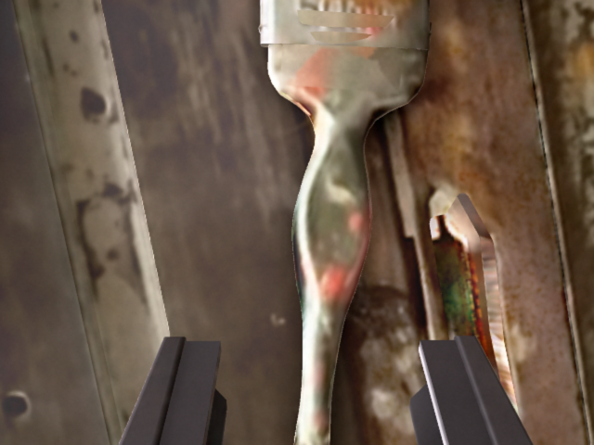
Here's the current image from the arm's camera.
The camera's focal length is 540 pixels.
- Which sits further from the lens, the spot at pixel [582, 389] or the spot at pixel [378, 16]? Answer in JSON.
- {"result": "spot at pixel [582, 389]"}
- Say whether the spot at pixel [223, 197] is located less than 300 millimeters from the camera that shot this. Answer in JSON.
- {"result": true}
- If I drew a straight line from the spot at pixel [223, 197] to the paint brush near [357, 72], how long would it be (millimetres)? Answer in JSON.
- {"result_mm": 59}
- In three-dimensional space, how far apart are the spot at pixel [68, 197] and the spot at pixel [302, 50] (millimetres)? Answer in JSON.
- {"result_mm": 94}
